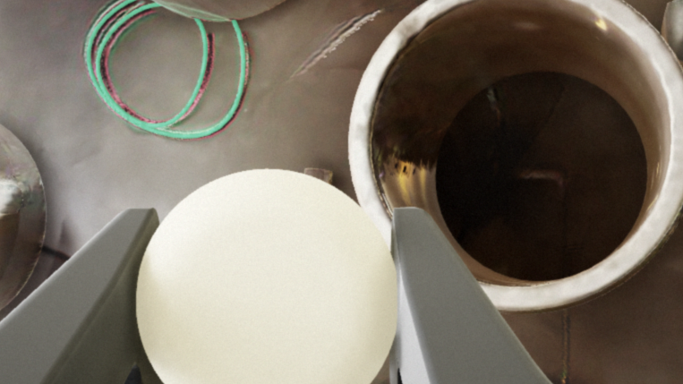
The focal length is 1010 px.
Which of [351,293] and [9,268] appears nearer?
[351,293]

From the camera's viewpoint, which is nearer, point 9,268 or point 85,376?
point 85,376

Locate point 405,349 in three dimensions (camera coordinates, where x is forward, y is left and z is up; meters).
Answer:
(0.078, -0.005, -0.012)

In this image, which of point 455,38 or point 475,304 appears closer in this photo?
point 475,304

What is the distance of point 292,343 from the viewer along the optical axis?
81 millimetres

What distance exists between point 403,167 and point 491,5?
7.9 centimetres

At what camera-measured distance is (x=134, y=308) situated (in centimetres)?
8.5

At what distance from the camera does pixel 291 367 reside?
0.267ft

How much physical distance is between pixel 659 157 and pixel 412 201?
0.096 m

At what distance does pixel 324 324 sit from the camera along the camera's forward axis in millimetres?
81

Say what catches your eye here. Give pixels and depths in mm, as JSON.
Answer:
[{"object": "metal sleeve", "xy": [387, 129], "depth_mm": 368}]

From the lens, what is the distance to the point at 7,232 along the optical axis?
0.491 meters

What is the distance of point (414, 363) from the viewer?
72mm

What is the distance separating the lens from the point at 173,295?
0.081 meters

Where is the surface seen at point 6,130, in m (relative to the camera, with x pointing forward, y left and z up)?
(0.531, 0.176, 0.032)

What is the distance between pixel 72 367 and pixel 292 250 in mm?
20

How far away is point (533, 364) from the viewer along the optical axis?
0.066 metres
